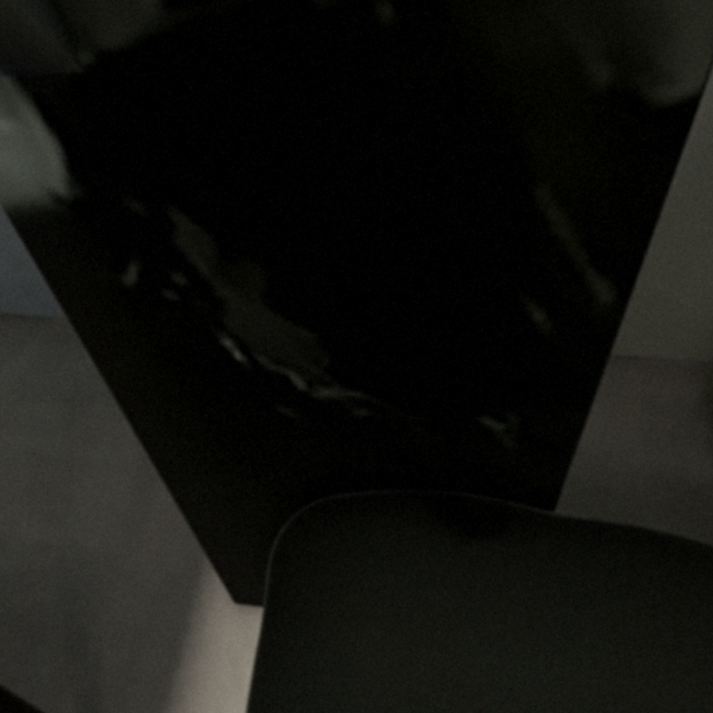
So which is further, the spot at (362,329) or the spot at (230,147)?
The spot at (362,329).
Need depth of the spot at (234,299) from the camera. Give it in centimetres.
About 25.7 cm.
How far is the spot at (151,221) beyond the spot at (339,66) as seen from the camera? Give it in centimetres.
About 4.4 cm.
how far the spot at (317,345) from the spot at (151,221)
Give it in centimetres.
About 7.7 cm.
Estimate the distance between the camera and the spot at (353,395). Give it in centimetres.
About 29.4 cm.
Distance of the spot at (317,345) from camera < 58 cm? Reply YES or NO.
YES.
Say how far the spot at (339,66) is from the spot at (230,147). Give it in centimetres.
About 4.0 cm.
